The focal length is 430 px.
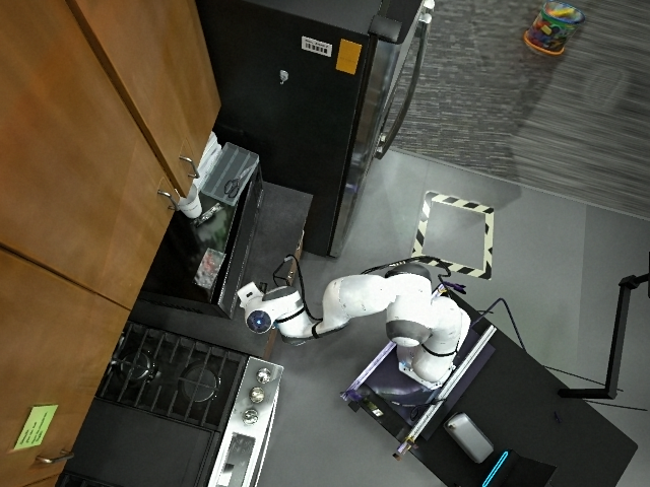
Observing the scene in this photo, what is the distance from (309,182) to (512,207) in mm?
1699

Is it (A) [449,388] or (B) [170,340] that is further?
(A) [449,388]

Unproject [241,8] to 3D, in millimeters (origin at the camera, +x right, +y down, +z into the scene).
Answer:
(-197, -552, 1003)

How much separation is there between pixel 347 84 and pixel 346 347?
1.67m

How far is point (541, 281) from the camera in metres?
2.67

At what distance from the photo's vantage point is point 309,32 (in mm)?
1010

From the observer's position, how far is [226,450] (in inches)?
55.80

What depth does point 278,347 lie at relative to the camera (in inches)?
95.71

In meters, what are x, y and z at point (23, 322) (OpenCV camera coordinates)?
(-0.508, 0.133, 0.722)

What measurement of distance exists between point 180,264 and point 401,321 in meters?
0.74

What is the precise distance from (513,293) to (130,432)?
7.216 ft

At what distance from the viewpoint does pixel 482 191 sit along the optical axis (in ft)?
9.35

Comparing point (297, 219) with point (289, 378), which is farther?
point (289, 378)

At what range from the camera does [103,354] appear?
3.402ft

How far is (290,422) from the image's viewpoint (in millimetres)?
2307

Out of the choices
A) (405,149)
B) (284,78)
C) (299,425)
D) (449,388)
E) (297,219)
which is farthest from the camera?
(405,149)

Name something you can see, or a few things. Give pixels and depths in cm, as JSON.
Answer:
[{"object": "clear plastic organizer box", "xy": [233, 158], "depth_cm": 148.9}, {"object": "cabinet door", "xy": [153, 59], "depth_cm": 86.8}, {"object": "stove grate", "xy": [211, 351], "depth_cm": 150.4}, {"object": "flat rectangular packet", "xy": [212, 259], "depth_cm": 137.6}]

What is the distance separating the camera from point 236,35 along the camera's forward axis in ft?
3.57
